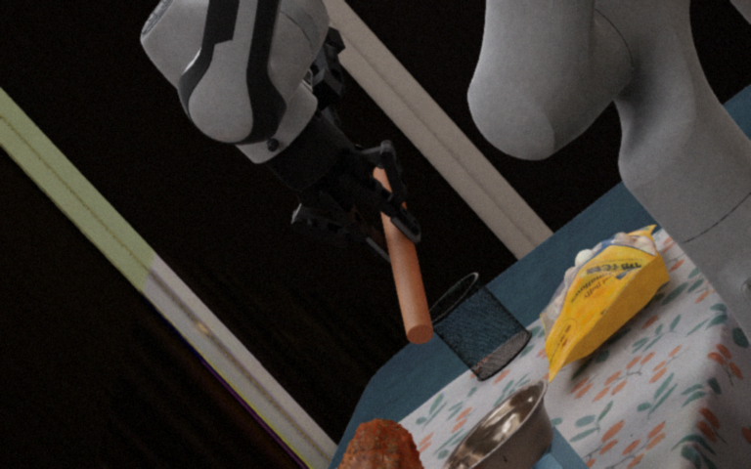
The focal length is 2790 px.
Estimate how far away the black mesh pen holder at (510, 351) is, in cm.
323.5
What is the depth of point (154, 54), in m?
2.642
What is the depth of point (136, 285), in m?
3.645
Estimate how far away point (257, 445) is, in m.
3.695
